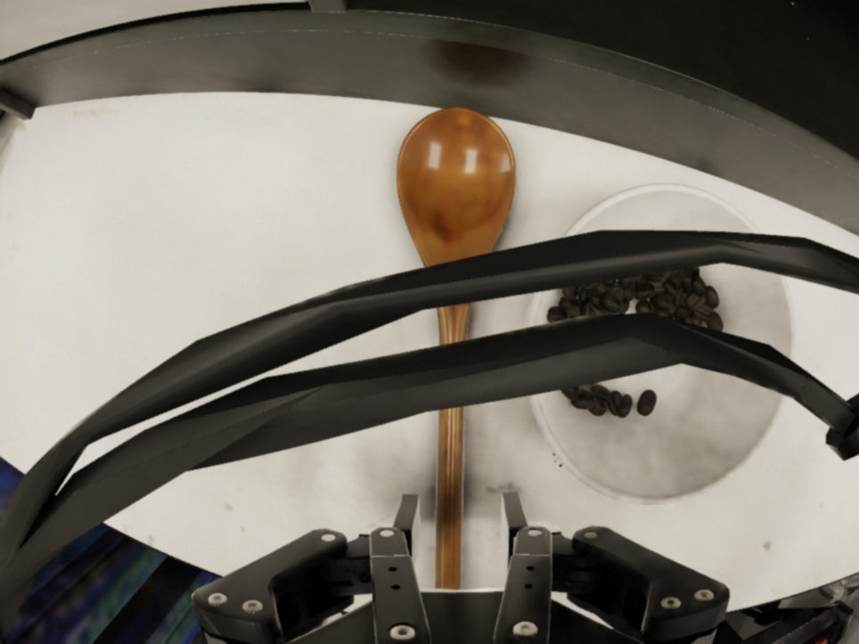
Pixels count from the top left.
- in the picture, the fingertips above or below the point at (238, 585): above
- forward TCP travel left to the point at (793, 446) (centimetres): 1.2
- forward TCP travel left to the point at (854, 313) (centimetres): 1.1
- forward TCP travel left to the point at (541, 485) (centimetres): 1.0
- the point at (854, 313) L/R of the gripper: right
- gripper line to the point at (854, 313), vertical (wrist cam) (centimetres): up 8.6
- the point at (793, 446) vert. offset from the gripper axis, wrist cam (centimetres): up 0.9
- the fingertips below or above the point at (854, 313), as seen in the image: below
